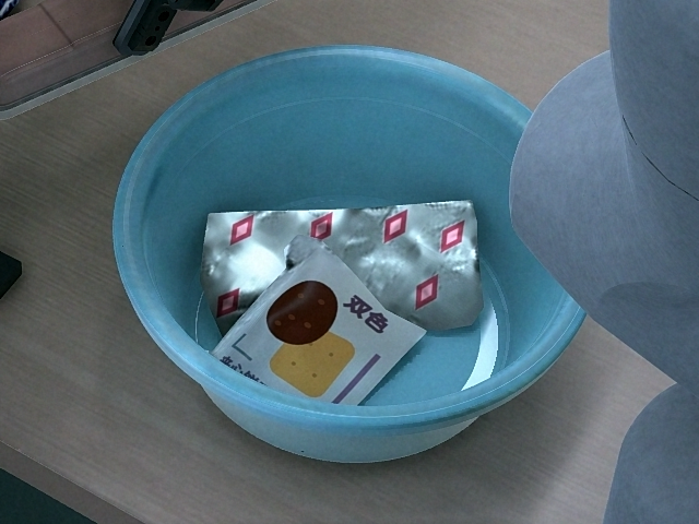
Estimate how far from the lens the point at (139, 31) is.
135 cm.
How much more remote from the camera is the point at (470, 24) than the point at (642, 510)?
47 cm.
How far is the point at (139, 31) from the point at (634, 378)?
32 cm.
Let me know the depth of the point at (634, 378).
137 cm.
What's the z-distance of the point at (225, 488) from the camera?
131 cm.
